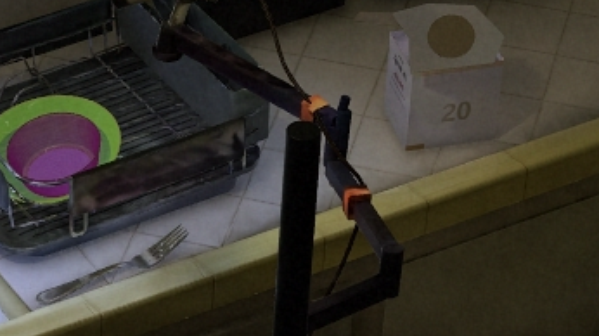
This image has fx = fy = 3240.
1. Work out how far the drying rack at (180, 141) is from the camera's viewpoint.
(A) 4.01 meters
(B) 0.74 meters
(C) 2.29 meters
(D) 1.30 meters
(A)
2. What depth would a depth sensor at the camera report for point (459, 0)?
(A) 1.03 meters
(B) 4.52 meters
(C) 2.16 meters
(B)
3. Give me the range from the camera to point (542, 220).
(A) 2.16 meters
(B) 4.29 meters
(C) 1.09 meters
(B)
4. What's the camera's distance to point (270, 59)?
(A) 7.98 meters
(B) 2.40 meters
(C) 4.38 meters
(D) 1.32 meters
(C)
